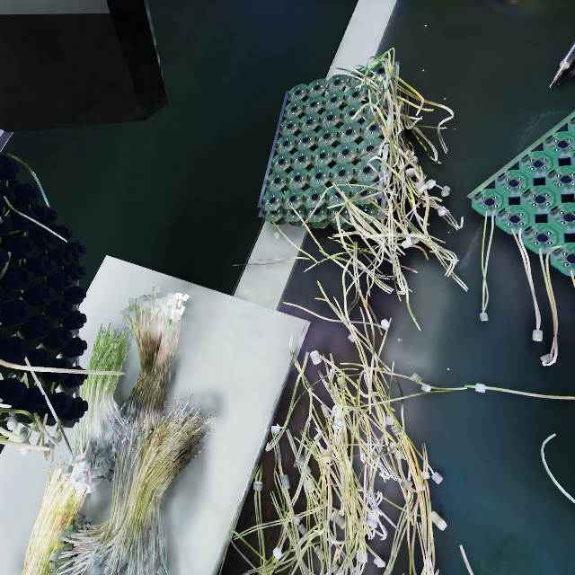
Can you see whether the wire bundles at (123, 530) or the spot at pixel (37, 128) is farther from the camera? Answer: the wire bundles at (123, 530)
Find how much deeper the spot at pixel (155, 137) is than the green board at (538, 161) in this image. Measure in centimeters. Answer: 19.0 cm
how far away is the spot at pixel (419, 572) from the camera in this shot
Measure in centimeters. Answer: 16.3 cm
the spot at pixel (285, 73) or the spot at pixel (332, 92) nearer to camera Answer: the spot at pixel (332, 92)
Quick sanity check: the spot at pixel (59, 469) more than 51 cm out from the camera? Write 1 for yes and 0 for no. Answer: 0
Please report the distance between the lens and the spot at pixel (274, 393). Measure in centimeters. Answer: 22.0 cm
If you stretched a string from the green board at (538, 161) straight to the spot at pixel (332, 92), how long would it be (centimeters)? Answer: 16.0 cm
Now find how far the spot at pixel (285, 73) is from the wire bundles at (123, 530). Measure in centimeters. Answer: 42.8 cm
